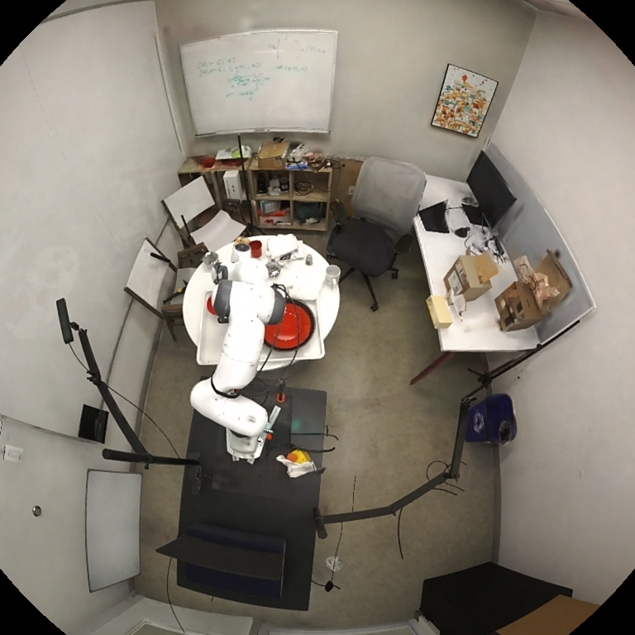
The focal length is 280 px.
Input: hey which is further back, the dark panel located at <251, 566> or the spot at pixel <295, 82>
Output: the spot at pixel <295, 82>
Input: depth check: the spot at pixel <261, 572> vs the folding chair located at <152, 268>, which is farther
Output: the folding chair located at <152, 268>
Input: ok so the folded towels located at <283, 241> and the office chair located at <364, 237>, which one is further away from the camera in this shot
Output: the office chair
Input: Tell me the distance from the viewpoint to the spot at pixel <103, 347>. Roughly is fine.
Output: 4 ft
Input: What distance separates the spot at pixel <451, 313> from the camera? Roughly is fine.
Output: 5 ft
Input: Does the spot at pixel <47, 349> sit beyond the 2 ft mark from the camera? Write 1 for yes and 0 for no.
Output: 1
